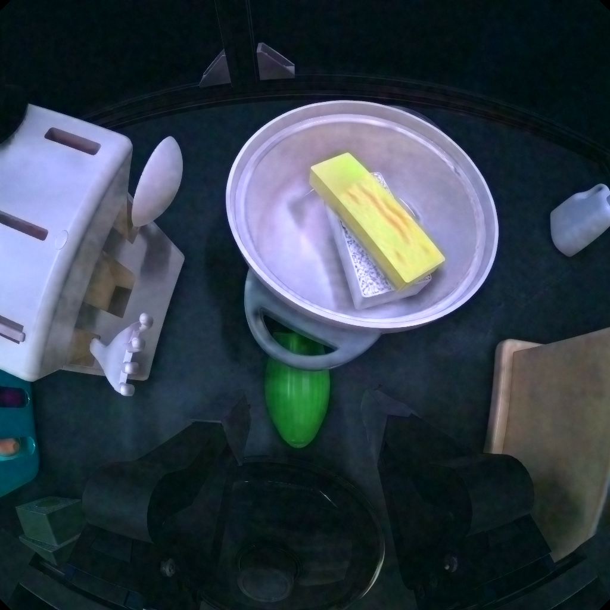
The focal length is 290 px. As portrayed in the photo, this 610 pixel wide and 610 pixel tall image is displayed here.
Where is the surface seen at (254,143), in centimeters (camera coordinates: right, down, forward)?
(-2.3, -7.3, 11.6)

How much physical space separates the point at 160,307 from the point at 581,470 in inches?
8.22

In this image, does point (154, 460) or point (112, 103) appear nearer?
point (154, 460)

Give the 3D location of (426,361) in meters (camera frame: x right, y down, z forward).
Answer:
(0.065, 0.030, 0.146)

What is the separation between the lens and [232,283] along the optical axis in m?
0.16

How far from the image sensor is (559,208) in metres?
0.16

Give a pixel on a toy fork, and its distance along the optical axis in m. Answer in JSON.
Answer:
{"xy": [123, 346], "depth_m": 0.076}

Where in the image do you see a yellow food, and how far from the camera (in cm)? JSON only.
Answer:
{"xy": [393, 248], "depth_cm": 12.0}

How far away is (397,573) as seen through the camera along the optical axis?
0.367 feet

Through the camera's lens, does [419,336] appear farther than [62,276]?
Yes

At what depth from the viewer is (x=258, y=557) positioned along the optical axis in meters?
0.10

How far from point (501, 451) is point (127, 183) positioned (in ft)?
0.70

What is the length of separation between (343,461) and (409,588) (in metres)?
0.08

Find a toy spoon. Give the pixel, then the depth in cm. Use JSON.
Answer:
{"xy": [149, 194], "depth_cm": 6.7}

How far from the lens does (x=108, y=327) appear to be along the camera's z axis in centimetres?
9.9

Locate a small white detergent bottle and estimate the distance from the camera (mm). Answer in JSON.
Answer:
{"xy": [575, 220], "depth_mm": 140}

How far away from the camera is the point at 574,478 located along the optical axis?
6.6 cm

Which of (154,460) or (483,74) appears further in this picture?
(483,74)

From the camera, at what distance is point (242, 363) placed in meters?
0.15

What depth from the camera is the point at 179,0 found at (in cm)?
11.2

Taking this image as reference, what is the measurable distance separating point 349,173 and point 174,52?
189 mm
